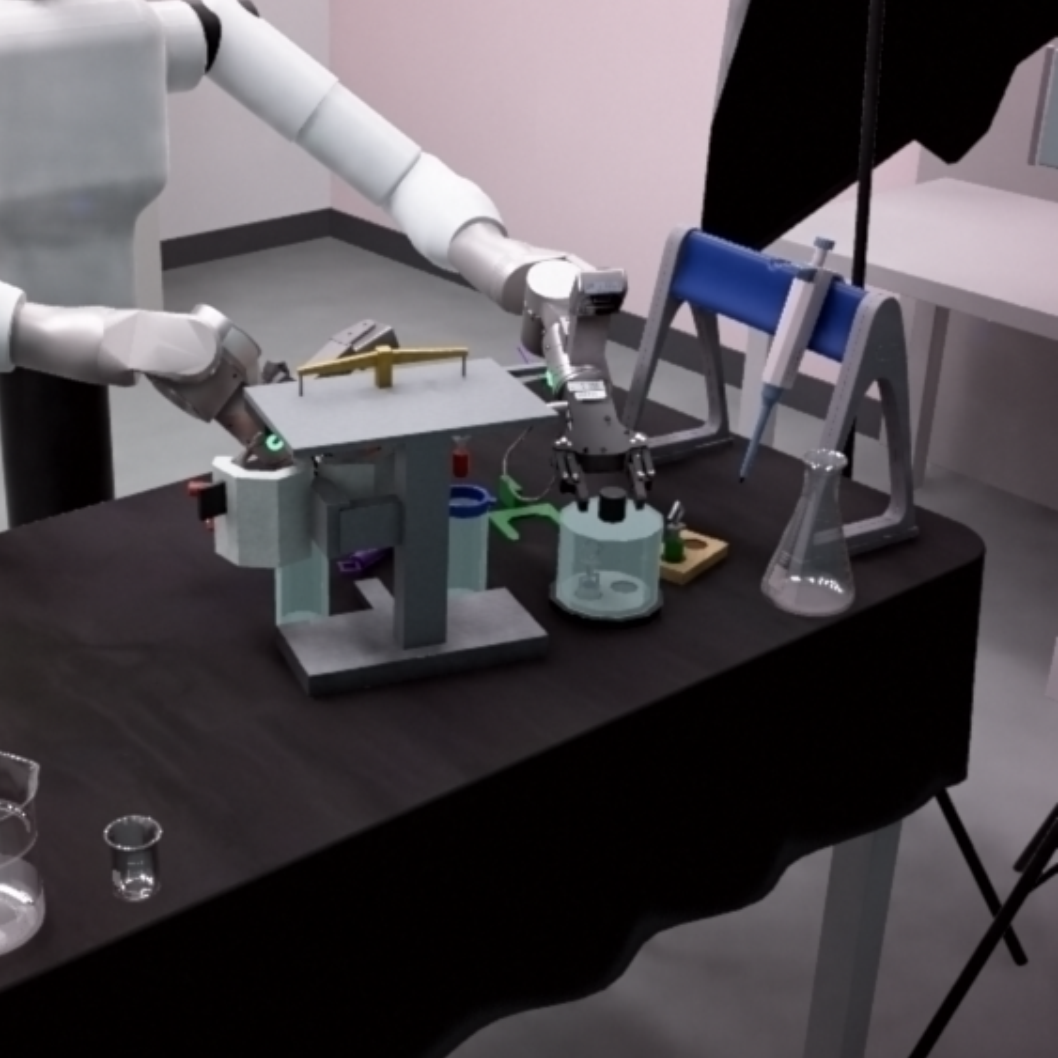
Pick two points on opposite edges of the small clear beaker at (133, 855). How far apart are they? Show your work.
Physical size ≈ 6.0 cm
Endpoints: (133, 815), (133, 901)
Size in the image = 901 - 815 = 86 px
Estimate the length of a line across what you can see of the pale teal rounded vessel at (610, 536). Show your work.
Physical size ≈ 11.7 cm
Endpoints: (606, 615), (613, 486)
Size in the image = √((613 - 606)² + (615 - 486)²) = 129 px
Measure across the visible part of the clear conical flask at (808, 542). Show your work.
Physical size ≈ 15.1 cm
Endpoints: (808, 451), (808, 615)
Size in the image = 615 - 451 = 164 px
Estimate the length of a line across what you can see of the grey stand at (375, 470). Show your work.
Physical size ≈ 28.1 cm
Endpoints: (355, 355), (412, 678)
Size in the image = √((412 - 355)² + (678 - 355)²) = 328 px
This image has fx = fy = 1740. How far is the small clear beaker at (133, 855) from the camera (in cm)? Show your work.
Depth = focal length · physical size / size in the image = 1740 · 6.0 / 86 = 121.4 cm
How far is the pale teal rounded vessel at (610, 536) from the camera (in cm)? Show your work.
Depth = focal length · physical size / size in the image = 1740 · 11.7 / 129 = 157.8 cm
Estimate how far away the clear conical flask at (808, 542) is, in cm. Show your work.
Depth = focal length · physical size / size in the image = 1740 · 15.1 / 164 = 160.2 cm
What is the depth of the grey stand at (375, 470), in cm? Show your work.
Depth = focal length · physical size / size in the image = 1740 · 28.1 / 328 = 149.1 cm
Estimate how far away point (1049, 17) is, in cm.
211.2
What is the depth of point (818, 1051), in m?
2.018
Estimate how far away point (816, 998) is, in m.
1.998
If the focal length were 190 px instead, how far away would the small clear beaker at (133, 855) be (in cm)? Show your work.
Depth = focal length · physical size / size in the image = 190 · 6.0 / 86 = 13.3 cm
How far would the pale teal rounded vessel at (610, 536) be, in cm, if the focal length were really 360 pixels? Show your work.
Depth = focal length · physical size / size in the image = 360 · 11.7 / 129 = 32.7 cm
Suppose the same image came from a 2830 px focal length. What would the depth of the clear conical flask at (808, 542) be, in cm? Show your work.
Depth = focal length · physical size / size in the image = 2830 · 15.1 / 164 = 260.6 cm
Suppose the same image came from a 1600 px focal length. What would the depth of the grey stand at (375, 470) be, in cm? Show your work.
Depth = focal length · physical size / size in the image = 1600 · 28.1 / 328 = 137.1 cm
